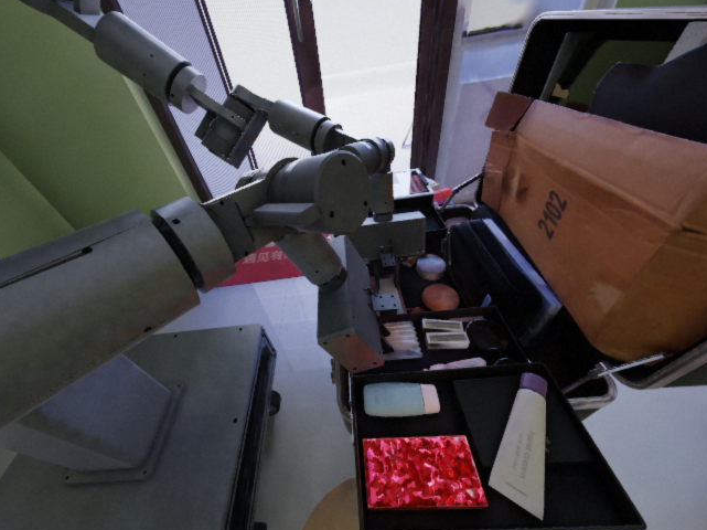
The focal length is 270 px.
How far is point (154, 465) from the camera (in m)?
0.556
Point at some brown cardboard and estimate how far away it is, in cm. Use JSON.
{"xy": [644, 207], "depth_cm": 29.9}
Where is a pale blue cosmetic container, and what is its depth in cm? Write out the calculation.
Location: (403, 404)
Edges: (364, 399), (422, 399)
Span in the image = 422 - 364 = 58 px
Physical span ≈ 7.5 cm
Distance = focal length × physical span / span in the image = 270 × 7.5 / 58 = 34.9 cm
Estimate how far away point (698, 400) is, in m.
0.858
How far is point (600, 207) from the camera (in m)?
0.361
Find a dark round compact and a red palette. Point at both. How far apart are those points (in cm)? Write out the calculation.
Dark round compact: pixel (484, 337), depth ≈ 43.1 cm
Red palette: pixel (438, 459), depth ≈ 30.1 cm
Gap across the image ≈ 15.9 cm
Depth gap = 43.1 - 30.1 = 13.0 cm
Total distance = √(gap across the image² + depth gap²) = √(15.9² + 13.0²) = 20.5 cm
